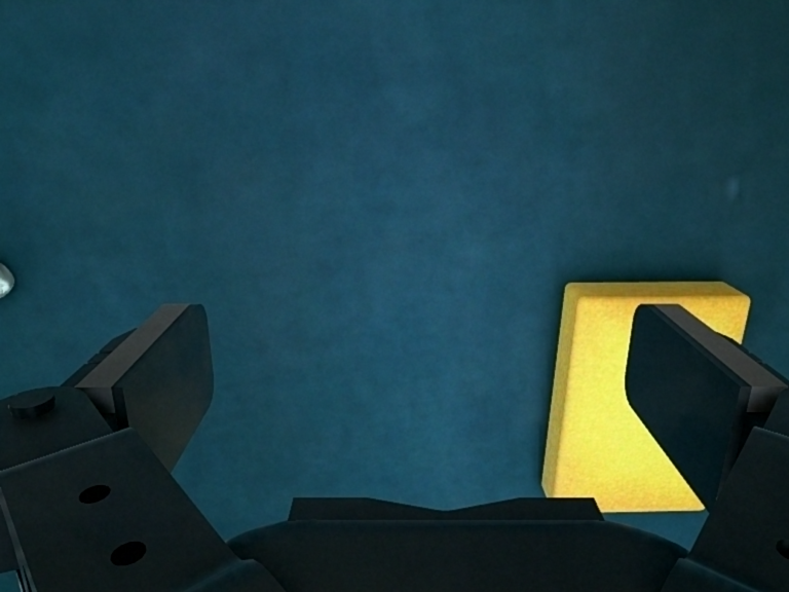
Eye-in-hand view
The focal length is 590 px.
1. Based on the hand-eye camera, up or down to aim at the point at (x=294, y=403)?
down
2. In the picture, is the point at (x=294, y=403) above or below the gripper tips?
below
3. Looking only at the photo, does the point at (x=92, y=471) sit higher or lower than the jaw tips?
lower
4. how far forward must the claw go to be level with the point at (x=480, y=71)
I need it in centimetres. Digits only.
11
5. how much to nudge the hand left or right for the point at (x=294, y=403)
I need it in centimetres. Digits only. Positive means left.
+5
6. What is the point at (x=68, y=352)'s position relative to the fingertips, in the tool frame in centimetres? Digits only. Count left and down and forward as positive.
[+14, +5, +11]
